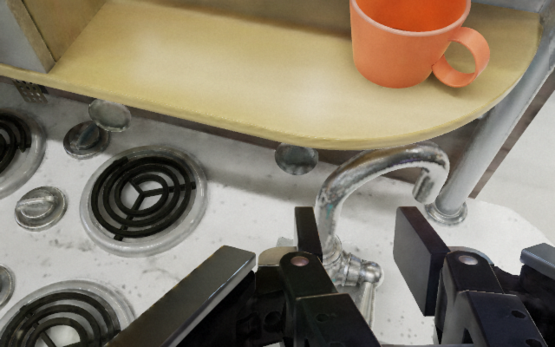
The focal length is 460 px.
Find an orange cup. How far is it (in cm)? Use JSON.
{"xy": [398, 46], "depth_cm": 21.8}
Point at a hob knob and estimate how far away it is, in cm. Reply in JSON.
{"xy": [81, 140], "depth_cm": 52.5}
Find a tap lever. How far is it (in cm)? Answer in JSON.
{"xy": [357, 271], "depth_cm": 39.5}
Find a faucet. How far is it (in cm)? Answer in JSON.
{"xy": [437, 164], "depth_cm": 30.7}
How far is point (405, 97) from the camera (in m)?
0.246
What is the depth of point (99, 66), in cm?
26.2
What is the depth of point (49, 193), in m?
0.490
